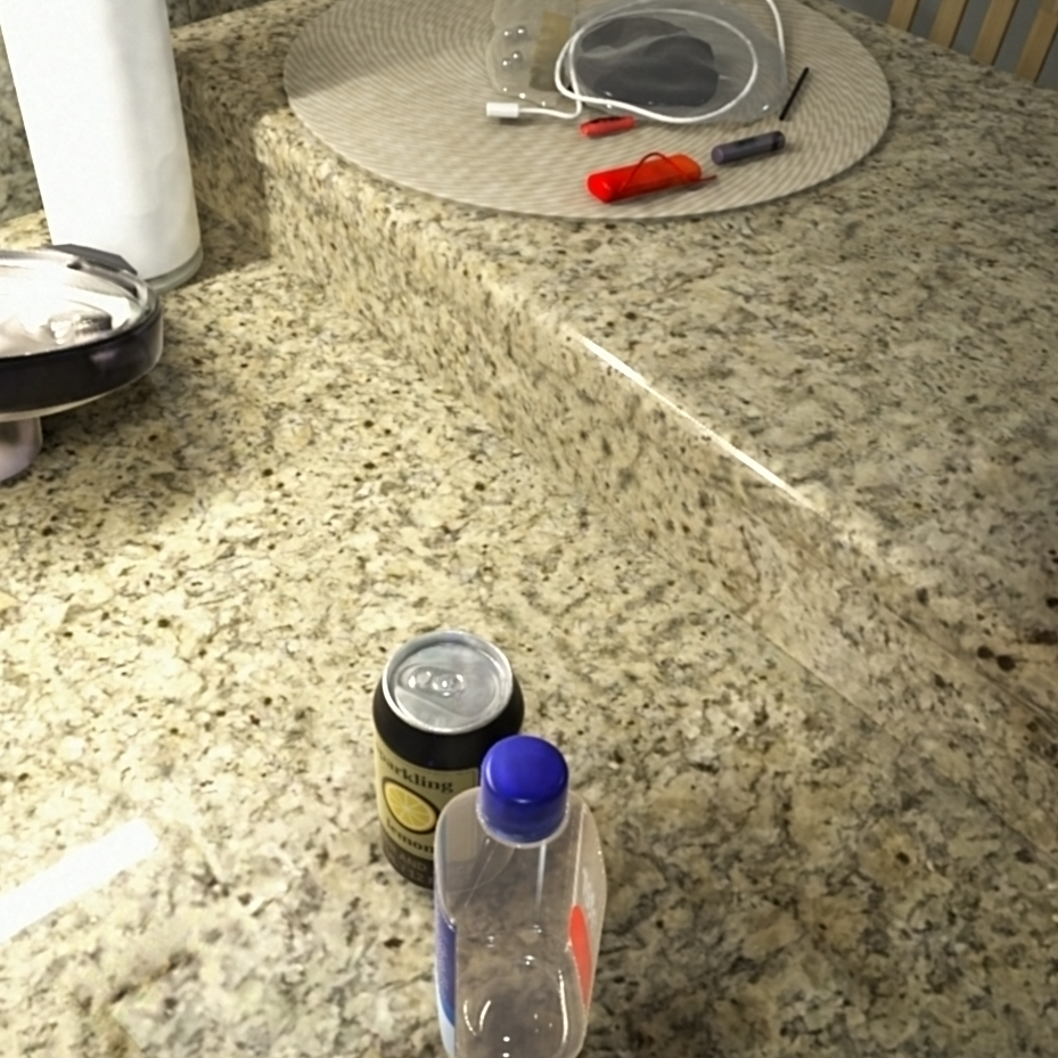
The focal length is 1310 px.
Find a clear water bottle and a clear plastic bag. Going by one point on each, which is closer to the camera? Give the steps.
Clear water bottle: at (507, 985), depth ≈ 48.7 cm
Clear plastic bag: at (665, 55), depth ≈ 94.7 cm
Comparison: 48.7 < 94.7
Answer: clear water bottle
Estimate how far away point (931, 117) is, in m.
0.943
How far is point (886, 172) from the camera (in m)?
0.884
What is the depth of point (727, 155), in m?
0.872
